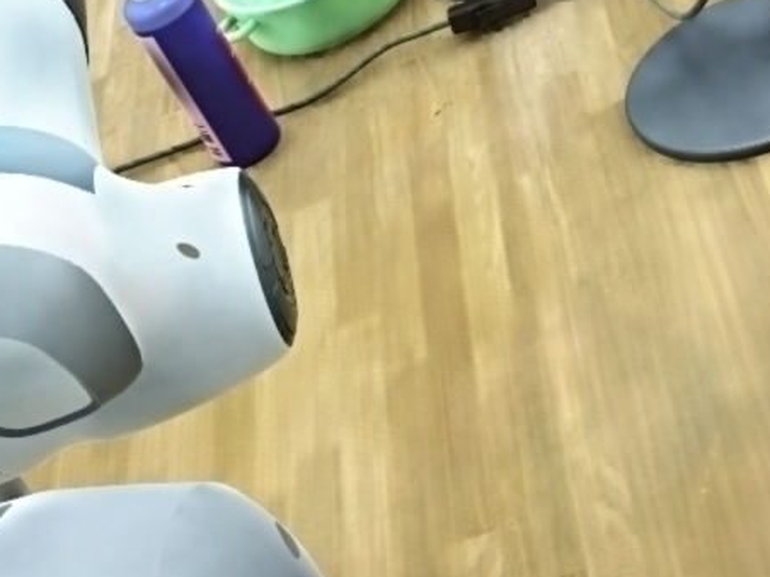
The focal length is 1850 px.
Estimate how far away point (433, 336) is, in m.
1.033
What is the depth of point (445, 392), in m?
0.994
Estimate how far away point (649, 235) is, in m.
1.011
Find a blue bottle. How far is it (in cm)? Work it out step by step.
Position in the image: (200, 80)
Edge pixels: (172, 92), (234, 53)
Size in the image = √((234 - 172)² + (92 - 53)²) = 73 px
Actual size ≈ 4.9 cm
Distance = focal length · actual size / size in the image = 1850 · 4.9 / 73 = 124.2 cm
